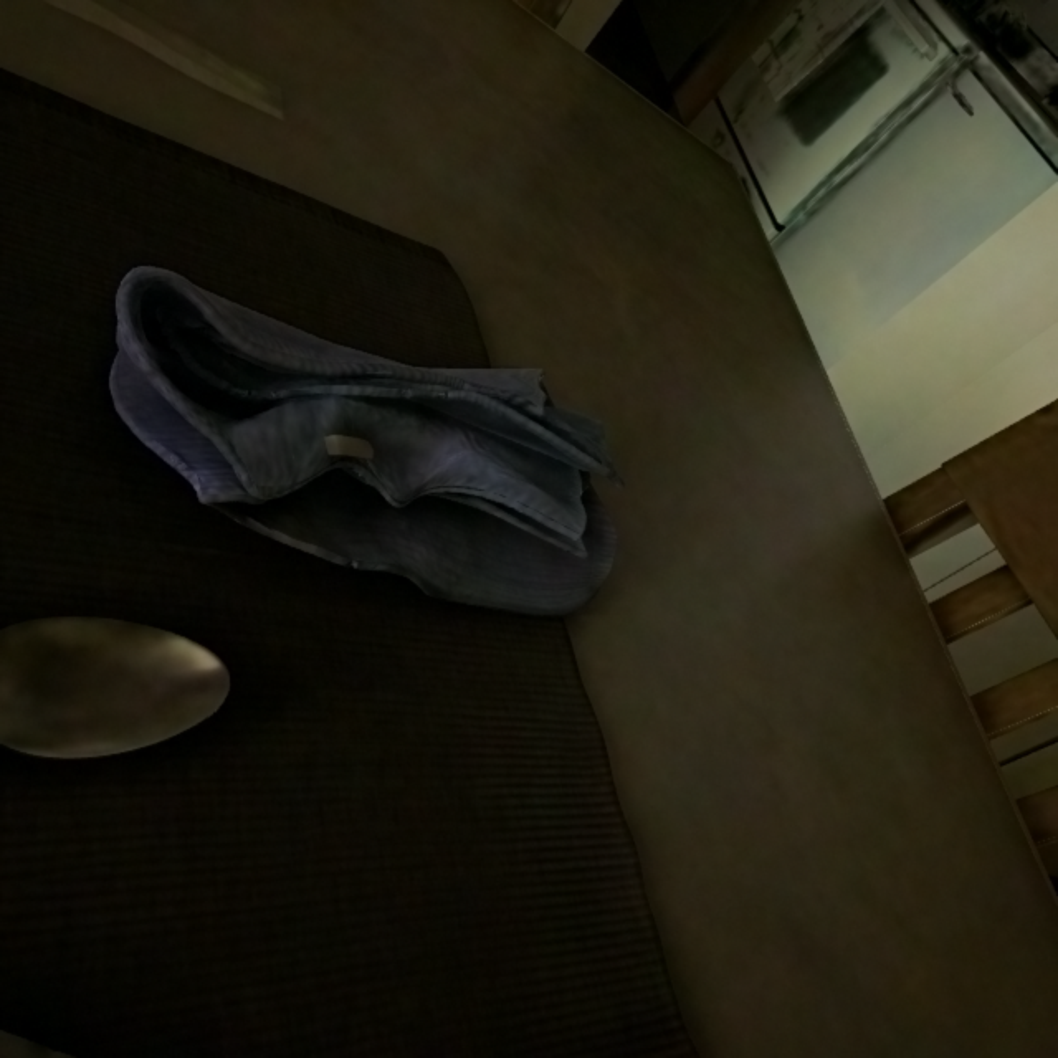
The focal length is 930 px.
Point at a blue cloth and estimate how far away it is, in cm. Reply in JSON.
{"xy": [280, 452], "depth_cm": 21.5}
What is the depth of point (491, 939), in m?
0.229
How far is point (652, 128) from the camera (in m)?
0.720
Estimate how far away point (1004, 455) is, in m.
0.562
